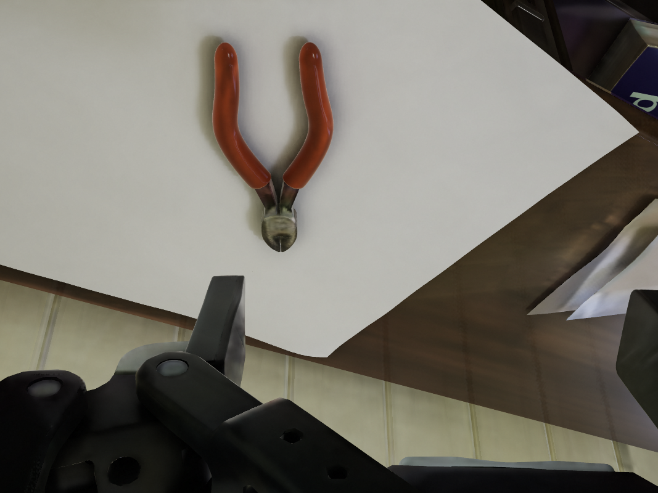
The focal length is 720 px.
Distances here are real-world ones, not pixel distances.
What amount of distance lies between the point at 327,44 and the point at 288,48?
0.015 meters

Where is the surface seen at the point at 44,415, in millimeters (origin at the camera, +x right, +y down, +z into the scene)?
(-40, 24, 101)

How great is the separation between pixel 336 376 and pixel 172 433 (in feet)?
1.387

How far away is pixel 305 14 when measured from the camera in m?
0.257

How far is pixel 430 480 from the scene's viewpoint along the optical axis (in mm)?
95

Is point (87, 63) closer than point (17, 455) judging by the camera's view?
No

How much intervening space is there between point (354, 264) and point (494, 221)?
0.079m

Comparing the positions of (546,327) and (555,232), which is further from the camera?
(546,327)

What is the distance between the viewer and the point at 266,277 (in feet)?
1.316

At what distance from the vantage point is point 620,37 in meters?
0.409

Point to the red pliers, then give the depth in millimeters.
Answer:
(311,83), 271 millimeters

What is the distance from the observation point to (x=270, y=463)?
87 mm

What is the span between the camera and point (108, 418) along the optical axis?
110mm

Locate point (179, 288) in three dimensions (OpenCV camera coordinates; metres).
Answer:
(-0.086, 0.024, 0.410)

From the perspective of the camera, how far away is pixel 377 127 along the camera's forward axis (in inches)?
12.00

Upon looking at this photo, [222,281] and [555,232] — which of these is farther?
[555,232]

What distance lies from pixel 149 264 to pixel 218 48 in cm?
16.3

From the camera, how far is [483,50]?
0.270m
